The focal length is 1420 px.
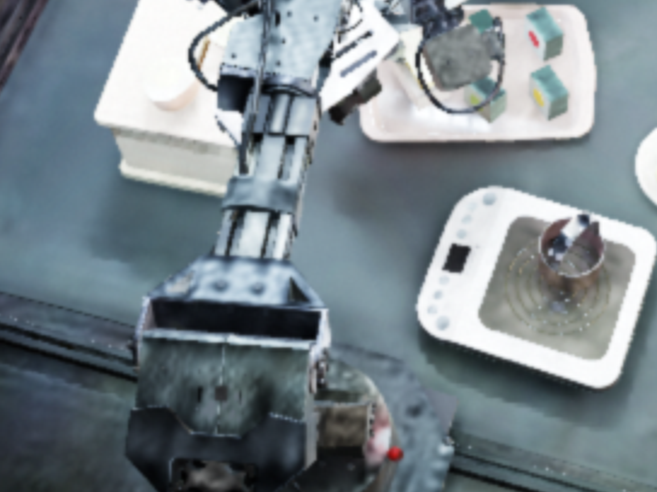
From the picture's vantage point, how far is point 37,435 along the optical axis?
123.1 cm

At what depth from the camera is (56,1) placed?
4.672 feet

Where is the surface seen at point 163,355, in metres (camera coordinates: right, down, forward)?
(-0.086, 0.057, 0.752)

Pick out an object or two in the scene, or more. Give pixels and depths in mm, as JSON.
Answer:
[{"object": "white toy appliance", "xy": [486, 273], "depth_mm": 1220}]

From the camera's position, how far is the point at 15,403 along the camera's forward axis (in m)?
1.245

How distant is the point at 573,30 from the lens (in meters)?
1.345

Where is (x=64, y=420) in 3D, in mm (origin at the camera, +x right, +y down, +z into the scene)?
(-224, 148, 1235)

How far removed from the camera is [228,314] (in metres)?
0.779

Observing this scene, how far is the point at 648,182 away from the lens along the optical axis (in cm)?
127.1

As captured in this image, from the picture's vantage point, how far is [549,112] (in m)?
1.297

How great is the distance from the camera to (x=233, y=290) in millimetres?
777
